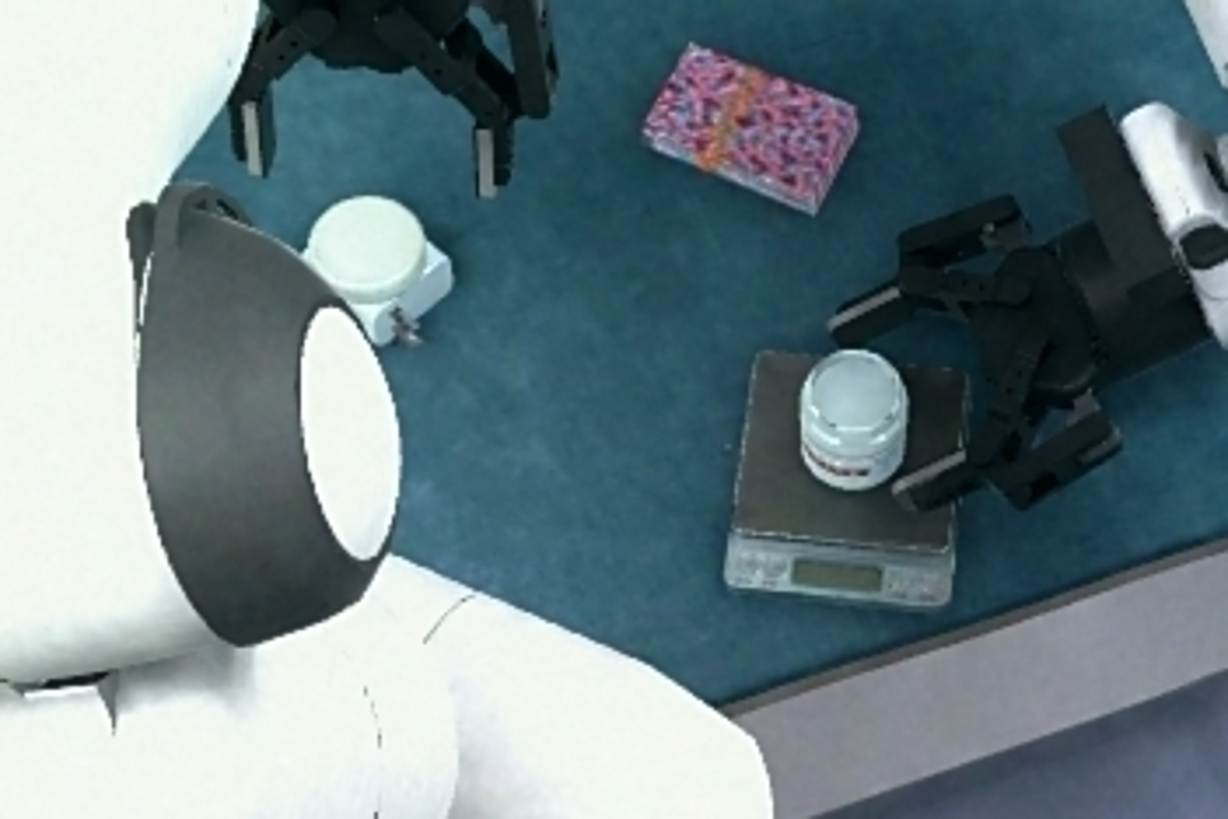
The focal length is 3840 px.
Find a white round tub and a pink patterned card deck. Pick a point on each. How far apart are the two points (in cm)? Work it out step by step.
White round tub: pixel (844, 456), depth ≈ 175.7 cm
Pink patterned card deck: pixel (795, 155), depth ≈ 187.1 cm
Gap in the image plane ≈ 16.0 cm
Depth gap = 187.1 - 175.7 = 11.4 cm
Distance = √(gap in the image plane² + depth gap²) = √(16.0² + 11.4²) = 19.6 cm
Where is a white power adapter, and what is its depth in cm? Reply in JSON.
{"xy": [379, 330], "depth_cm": 181.9}
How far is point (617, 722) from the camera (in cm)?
129.6
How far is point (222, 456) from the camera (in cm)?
97.2
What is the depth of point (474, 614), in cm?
132.0
